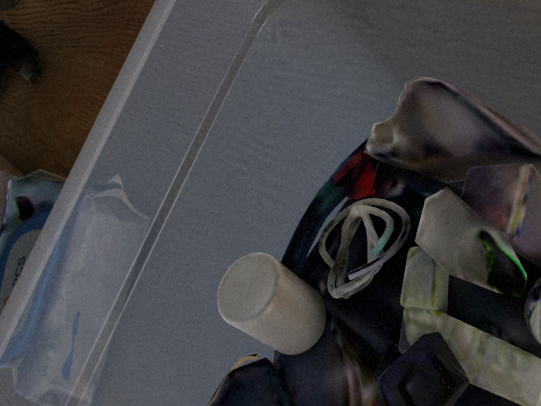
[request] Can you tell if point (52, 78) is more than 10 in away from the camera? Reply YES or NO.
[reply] YES
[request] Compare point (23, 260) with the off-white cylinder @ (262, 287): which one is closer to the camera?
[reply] the off-white cylinder @ (262, 287)
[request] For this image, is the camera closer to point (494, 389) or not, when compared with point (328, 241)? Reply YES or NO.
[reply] YES
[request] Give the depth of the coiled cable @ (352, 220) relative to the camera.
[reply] approximately 14.1 in
